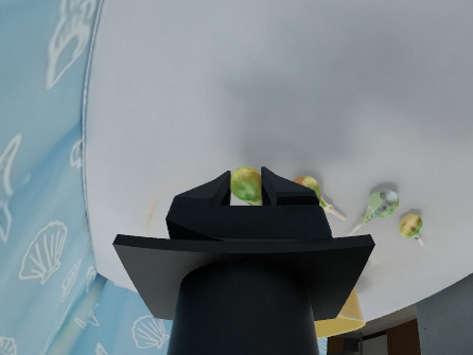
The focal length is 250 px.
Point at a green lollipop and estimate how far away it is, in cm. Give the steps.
Pixel: (246, 192)
Endpoints: (246, 166), (246, 202)
Size in pixels = 202 - 166 = 36 px
True size ≈ 2.7 cm
Distance from the camera = focal length × true size / size in pixels = 250 × 2.7 / 36 = 18.8 cm
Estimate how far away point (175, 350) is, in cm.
6.0
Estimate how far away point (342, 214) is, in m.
0.234
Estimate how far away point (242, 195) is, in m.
0.181
